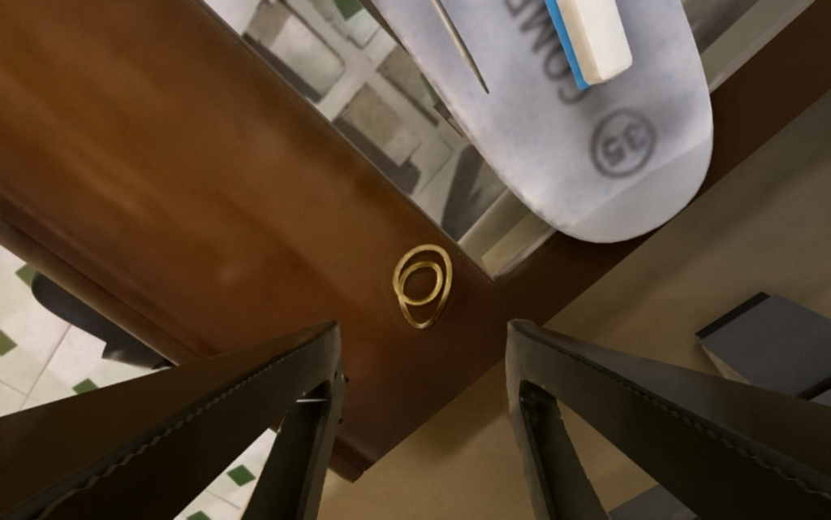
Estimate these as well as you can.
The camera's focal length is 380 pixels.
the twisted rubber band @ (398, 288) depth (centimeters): 11.8
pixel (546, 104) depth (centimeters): 9.6
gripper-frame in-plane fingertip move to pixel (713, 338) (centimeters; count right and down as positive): 15.9, 6.2
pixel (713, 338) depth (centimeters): 20.5
